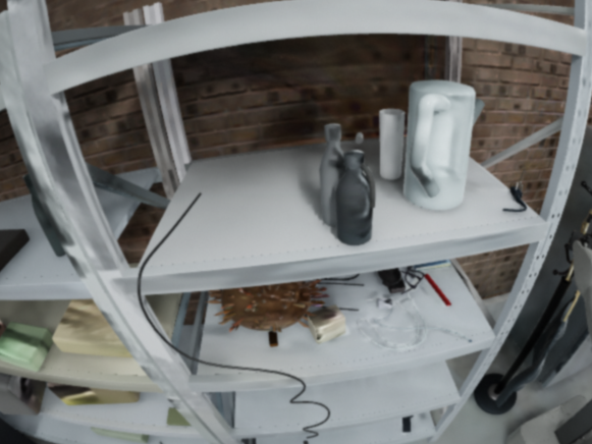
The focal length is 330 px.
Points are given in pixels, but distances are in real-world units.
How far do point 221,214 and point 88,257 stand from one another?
321 mm

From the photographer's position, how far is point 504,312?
0.77 metres

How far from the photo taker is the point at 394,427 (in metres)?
1.36

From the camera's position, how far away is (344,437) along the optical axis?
135.2 cm

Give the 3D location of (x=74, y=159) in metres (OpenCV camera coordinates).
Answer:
(-0.376, -0.105, 0.460)

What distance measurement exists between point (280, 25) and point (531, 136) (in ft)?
2.02

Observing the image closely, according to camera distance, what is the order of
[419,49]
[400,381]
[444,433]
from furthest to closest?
[444,433] > [400,381] > [419,49]

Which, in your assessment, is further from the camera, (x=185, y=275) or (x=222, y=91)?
(x=222, y=91)

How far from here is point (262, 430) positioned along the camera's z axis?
3.479 ft

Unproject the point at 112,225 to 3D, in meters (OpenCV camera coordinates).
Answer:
(-0.485, 0.010, 0.771)

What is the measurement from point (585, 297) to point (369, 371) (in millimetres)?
623

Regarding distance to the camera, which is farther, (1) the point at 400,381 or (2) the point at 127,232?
(2) the point at 127,232

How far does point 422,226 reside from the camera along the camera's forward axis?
62.8 cm

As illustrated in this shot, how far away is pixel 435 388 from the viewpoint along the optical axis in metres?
1.11

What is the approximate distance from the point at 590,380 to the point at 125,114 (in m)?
2.99

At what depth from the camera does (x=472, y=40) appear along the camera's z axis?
0.96m

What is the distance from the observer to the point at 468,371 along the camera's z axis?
1.71 metres
